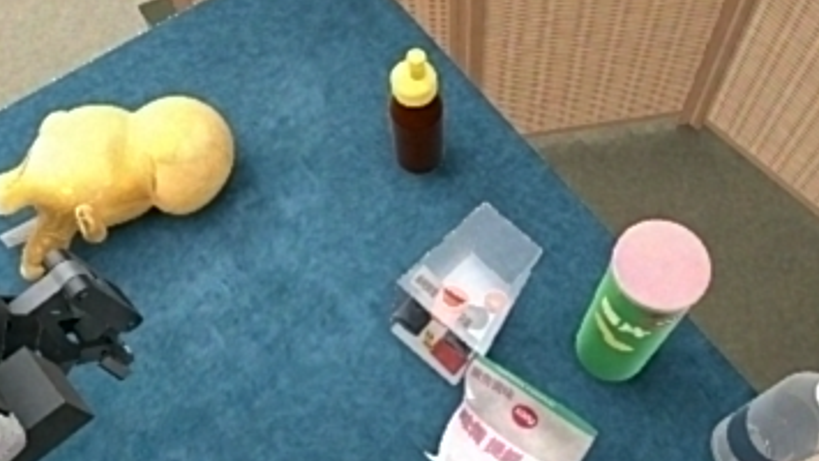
Estimate the true distance between the clear plastic box near (448, 300) and the green canister near (617, 356). In inches, please. Roughly is fine. Reply in plain English.
=> My estimate is 6 inches.
I'm curious how wide the clear plastic box is. In inches, please. Roughly is fine. Reply in plain English.
=> About 4 inches across.
What's the span of the clear plastic box along its longest direction, in inches? Roughly is fine. Reply in plain English.
=> It comes to about 6 inches.
Work out how far the green canister near (617, 356) is from the camera's viewpoint. In inches, please. Roughly is fine. Reply in plain English.
=> Approximately 26 inches.
